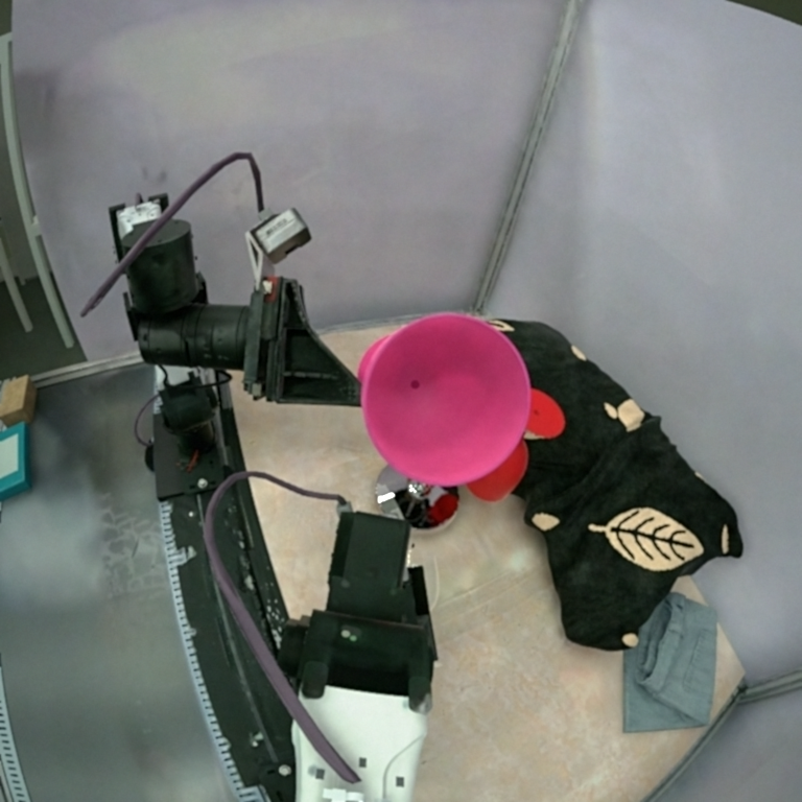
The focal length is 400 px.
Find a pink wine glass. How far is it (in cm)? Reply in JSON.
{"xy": [455, 410], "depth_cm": 26.4}
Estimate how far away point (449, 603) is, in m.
0.528
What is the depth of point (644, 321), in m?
0.649
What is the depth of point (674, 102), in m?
0.435
